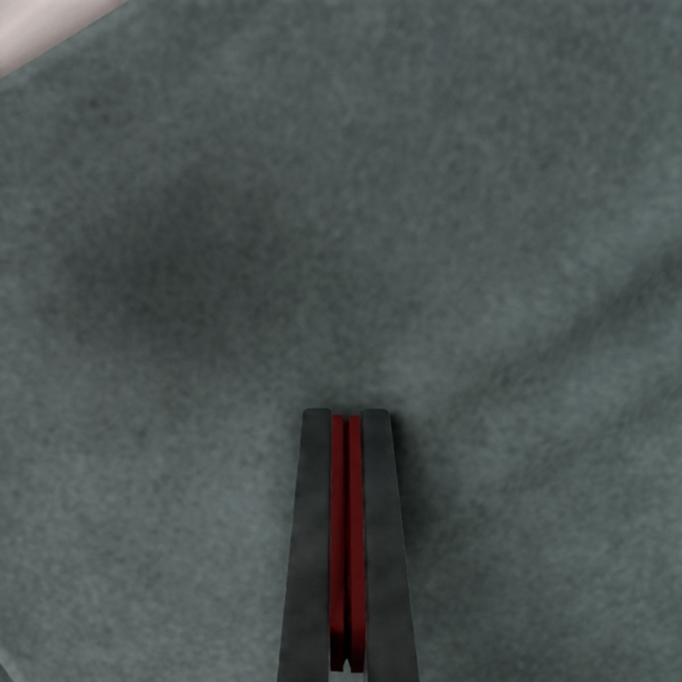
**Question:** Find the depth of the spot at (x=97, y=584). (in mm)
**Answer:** From where the picture was taken, the spot at (x=97, y=584) is about 131 mm away.

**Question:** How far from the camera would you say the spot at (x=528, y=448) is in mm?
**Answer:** In camera coordinates, the spot at (x=528, y=448) has a depth of 121 mm.

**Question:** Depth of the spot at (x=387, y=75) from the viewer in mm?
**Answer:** Judging by eye, the spot at (x=387, y=75) is 110 mm from the camera.

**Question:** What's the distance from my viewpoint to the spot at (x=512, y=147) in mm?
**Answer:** The camera depth at the spot at (x=512, y=147) is 112 mm.

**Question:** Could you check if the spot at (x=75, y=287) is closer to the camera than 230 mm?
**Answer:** Yep.

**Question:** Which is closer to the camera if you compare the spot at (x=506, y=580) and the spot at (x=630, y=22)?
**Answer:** Looking at the spot at (x=506, y=580) and the spot at (x=630, y=22), what sits nearer the lens is the spot at (x=630, y=22).

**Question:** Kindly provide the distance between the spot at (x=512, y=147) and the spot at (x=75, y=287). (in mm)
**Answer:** The direct distance between the spot at (x=512, y=147) and the spot at (x=75, y=287) works out to 85 mm.

